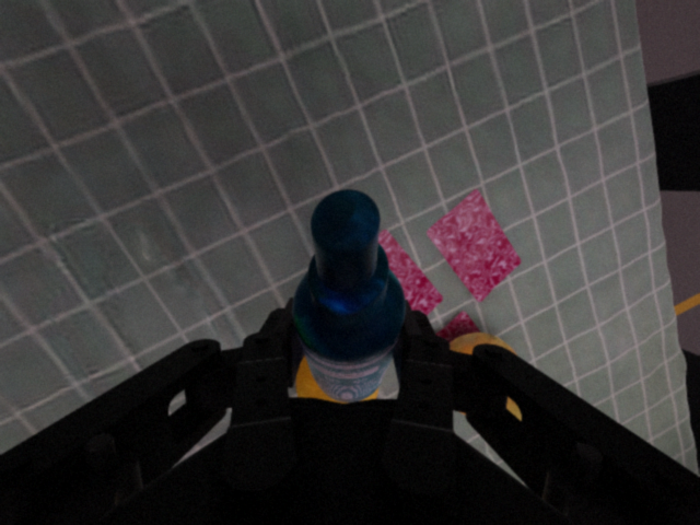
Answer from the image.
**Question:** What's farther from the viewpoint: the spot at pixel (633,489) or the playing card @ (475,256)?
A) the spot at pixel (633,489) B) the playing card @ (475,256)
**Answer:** B)

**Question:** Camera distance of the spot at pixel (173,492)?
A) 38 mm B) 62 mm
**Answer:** B)

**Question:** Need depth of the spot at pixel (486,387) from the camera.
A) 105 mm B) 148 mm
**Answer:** A)

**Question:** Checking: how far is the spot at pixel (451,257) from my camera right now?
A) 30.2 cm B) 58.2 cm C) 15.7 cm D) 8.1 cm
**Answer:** A)

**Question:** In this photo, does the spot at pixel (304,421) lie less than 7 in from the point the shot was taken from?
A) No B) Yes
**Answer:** B)

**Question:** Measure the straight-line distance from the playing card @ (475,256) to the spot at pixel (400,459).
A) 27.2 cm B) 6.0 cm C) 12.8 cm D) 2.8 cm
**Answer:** A)

